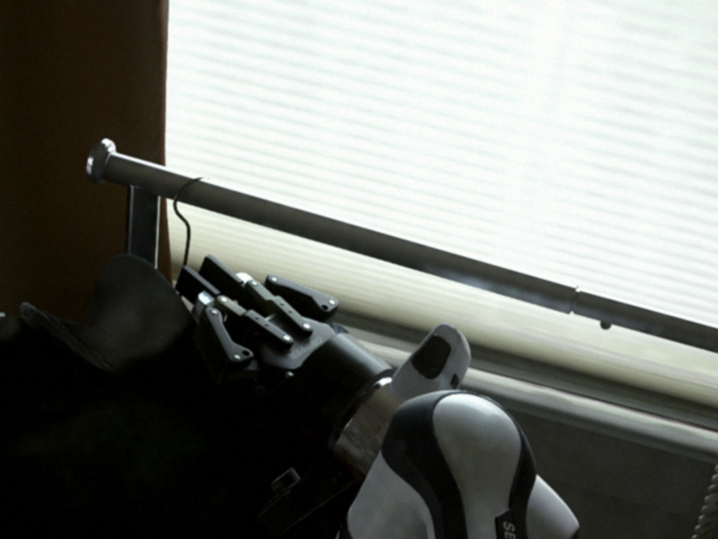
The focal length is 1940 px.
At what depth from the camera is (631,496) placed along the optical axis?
268.4 centimetres

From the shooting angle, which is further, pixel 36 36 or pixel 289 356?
pixel 36 36

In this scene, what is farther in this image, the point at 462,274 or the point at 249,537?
the point at 249,537

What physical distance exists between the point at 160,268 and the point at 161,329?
1156mm

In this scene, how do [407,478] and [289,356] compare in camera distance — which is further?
[289,356]

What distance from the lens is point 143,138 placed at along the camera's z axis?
2456 mm

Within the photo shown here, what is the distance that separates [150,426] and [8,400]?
0.12m

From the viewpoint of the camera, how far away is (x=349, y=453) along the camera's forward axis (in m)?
1.38

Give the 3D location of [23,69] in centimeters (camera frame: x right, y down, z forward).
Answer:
(-42.5, -25.4, 245.7)

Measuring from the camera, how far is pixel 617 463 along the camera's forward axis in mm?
2657

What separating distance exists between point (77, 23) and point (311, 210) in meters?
1.06

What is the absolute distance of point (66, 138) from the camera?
8.285 ft

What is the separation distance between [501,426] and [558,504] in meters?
0.13

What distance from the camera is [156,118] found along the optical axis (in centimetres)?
242.7

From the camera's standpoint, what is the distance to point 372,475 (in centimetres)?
127.2

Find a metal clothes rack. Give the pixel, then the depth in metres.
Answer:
(213, 201), 1.434 metres

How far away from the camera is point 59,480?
152.6 cm

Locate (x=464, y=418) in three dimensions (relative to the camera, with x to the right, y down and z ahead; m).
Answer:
(0.067, 0.095, 1.238)
